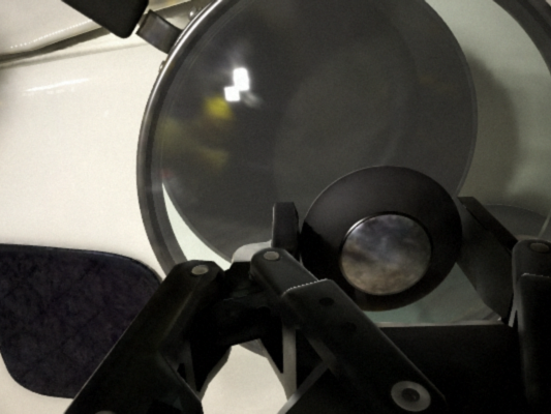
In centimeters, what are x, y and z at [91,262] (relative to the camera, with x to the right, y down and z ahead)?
(-16.3, 4.9, 41.5)

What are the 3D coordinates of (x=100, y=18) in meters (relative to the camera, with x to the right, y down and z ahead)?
(-0.089, -0.096, 0.238)

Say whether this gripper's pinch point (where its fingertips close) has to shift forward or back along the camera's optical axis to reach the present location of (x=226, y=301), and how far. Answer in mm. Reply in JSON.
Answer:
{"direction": "back", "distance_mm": 56}

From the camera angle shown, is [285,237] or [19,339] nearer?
[285,237]

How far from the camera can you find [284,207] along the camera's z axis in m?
0.158

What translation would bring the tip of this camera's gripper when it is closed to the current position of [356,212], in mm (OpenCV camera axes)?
(-11, -3, -27)

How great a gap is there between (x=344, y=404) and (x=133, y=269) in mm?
366

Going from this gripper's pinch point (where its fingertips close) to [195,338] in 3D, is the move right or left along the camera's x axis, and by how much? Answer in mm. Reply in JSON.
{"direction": "left", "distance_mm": 56}

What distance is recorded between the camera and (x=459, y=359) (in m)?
0.088

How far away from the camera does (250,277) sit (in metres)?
0.123

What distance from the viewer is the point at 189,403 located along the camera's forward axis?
0.254ft

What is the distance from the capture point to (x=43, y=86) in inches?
14.47

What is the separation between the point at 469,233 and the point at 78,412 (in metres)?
0.122

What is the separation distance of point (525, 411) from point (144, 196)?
6.18 inches

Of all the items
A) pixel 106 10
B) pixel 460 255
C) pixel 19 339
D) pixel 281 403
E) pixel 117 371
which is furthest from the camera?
pixel 281 403

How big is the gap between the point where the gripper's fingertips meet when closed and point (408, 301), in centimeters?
3.2

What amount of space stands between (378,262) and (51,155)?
330 millimetres

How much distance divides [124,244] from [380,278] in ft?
1.044

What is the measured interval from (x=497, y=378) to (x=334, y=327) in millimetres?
30

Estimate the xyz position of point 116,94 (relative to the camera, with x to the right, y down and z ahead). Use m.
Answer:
(-0.126, -0.089, 0.370)

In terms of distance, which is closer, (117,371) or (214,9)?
(117,371)

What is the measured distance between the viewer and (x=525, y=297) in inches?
3.74

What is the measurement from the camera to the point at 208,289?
0.111m

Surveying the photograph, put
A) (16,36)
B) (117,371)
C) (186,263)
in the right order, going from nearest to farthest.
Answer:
(117,371), (186,263), (16,36)

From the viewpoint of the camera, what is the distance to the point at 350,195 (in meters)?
0.145

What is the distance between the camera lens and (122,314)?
0.431 m

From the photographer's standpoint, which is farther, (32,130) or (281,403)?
(281,403)
